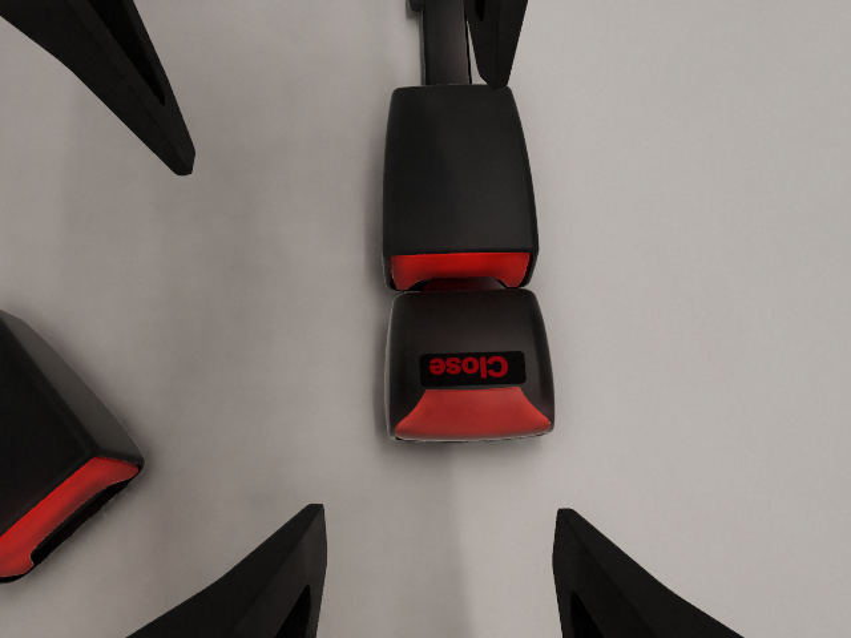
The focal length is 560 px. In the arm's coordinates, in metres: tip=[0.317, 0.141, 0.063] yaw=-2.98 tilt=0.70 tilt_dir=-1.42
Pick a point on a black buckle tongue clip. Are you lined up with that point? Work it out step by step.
Black buckle tongue clip: at (482, 368)
Spot straight below the gripper: (437, 522)
Error right in the picture ≈ 0.012 m
Error up in the picture ≈ 0.042 m
Picture right, in the arm's axes = (cos(yaw), sin(yaw)) = (cos(-2.98), sin(-2.98)) = (-0.987, -0.161)
Picture up, in the arm's axes = (-sin(yaw), cos(yaw)) = (0.161, -0.987)
Move = error right * picture right + error up * picture up = 0.012 * (-0.987, -0.161) + 0.042 * (0.161, -0.987) = (-0.005, -0.043) m
Goal = tip + move = (0.317, 0.141) + (-0.005, -0.043) = (0.312, 0.098) m
Length of the move = sqrt((-0.005)^2 + (-0.043)^2) = 0.043 m
Lined up (within 0.02 m)? 0.043 >= 0.02, so no
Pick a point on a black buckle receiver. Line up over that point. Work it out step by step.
Black buckle receiver: at (476, 157)
Spot straight below the gripper: (437, 522)
Error right in the picture ≈ 0.012 m
Error up in the picture ≈ 0.112 m
Picture right, in the arm's axes = (cos(yaw), sin(yaw)) = (cos(-2.98), sin(-2.98)) = (-0.987, -0.161)
Picture up, in the arm's axes = (-sin(yaw), cos(yaw)) = (0.161, -0.987)
Move = error right * picture right + error up * picture up = 0.012 * (-0.987, -0.161) + 0.112 * (0.161, -0.987) = (0.006, -0.112) m
Goal = tip + move = (0.317, 0.141) + (0.006, -0.112) = (0.323, 0.029) m
Length of the move = sqrt(0.006^2 + (-0.112)^2) = 0.112 m
Already lined up (within 0.02 m)? 0.112 >= 0.02, so no
